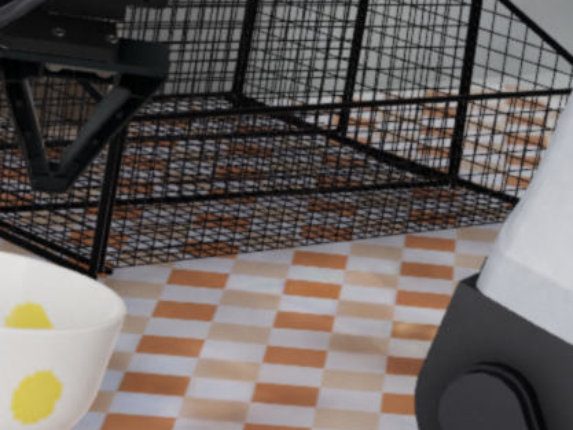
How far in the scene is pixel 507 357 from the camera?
3.326ft

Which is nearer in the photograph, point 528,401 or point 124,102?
point 528,401

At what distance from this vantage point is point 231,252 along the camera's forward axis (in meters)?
1.552

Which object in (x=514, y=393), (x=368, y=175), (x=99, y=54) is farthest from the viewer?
(x=368, y=175)

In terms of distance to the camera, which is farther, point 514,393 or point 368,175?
point 368,175

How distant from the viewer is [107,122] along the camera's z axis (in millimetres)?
1122

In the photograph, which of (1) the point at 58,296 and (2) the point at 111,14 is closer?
(2) the point at 111,14

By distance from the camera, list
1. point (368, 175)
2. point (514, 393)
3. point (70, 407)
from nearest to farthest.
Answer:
point (514, 393) < point (70, 407) < point (368, 175)

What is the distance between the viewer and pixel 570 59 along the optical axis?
1.782 meters

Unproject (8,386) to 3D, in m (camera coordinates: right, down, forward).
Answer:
(-0.113, 0.070, 1.174)

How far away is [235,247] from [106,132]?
1.471 feet

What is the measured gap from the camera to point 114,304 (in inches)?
48.50

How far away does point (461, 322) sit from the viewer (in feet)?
3.346

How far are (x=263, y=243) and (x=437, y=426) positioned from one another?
54.8cm

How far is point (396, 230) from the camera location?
167.0cm

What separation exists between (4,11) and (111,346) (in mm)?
271

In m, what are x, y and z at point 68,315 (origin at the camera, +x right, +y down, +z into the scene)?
(-0.095, 0.044, 1.260)

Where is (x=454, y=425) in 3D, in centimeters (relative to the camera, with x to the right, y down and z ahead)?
(5.9, 7.4, 101.1)

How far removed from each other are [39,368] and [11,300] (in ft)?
0.328

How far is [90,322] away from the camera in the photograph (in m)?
1.249

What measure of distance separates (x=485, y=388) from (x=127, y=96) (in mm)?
192

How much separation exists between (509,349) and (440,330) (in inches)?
1.05

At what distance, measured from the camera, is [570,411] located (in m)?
1.007
